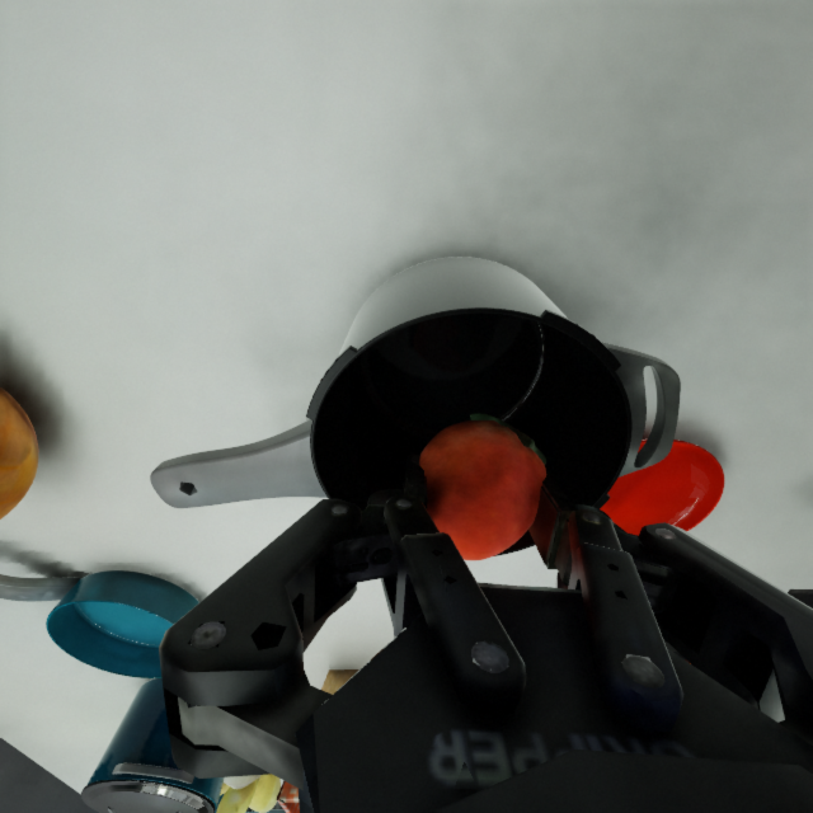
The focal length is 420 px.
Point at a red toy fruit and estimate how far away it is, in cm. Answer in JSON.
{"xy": [461, 460], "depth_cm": 14.3}
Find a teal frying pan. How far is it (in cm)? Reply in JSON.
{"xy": [89, 620], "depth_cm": 35.7}
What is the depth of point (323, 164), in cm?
17.0
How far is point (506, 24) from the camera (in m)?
0.15
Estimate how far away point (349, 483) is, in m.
0.18
